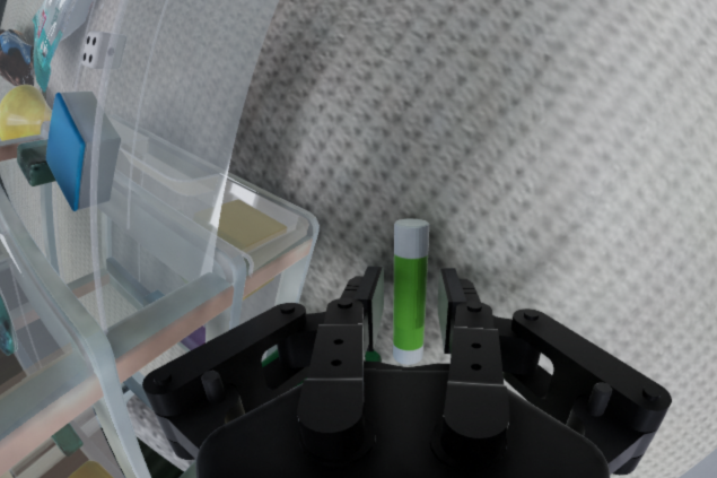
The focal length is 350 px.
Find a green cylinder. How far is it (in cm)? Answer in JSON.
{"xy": [408, 285], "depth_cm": 15.6}
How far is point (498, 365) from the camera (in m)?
0.075
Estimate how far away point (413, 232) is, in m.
0.149
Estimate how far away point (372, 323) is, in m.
0.124
